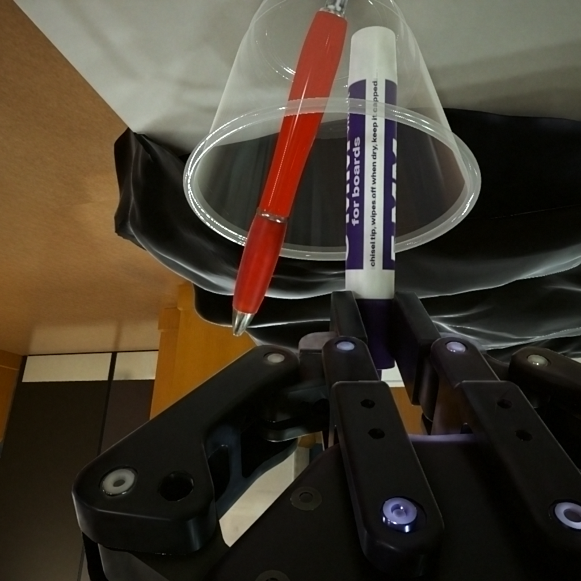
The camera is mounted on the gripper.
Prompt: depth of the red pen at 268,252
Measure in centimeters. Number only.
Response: 18.7

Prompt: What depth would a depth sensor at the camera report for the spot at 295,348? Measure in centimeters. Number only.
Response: 49.7

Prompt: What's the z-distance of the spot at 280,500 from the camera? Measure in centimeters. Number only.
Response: 8.2

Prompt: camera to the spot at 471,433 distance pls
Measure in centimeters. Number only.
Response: 10.2

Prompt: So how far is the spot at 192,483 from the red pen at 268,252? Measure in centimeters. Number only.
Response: 11.5

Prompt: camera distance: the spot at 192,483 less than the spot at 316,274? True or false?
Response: True

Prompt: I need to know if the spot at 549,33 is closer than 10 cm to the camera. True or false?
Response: False

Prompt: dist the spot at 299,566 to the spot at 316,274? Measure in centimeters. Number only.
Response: 16.7

